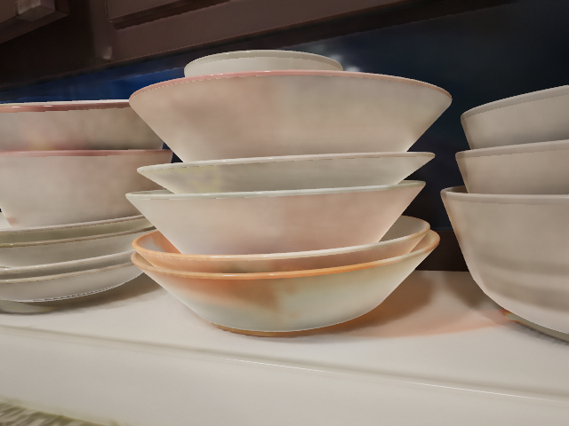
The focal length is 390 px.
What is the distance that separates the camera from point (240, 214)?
18.3cm

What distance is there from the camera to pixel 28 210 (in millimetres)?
281

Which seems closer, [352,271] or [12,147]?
[352,271]

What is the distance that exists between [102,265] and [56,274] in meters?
0.03

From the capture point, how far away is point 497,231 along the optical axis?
0.602 feet

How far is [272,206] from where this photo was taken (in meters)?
0.18

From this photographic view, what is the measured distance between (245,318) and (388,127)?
0.12 metres

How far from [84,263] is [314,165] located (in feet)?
0.62

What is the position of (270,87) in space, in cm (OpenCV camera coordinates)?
(-0.6, -5.5, 17.3)

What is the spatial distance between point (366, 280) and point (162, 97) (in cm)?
13.5

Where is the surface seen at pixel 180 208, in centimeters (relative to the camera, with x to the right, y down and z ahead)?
(-5.0, -0.2, 19.0)

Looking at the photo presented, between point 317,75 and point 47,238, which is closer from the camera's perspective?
point 317,75

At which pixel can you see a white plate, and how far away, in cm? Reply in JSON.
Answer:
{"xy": [92, 283], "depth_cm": 29.5}

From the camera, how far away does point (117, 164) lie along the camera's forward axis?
286 mm

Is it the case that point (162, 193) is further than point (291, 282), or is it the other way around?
point (162, 193)

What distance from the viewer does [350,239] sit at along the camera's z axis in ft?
0.68

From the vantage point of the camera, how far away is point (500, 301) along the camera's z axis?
20.5cm

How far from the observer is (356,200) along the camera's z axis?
0.612 ft
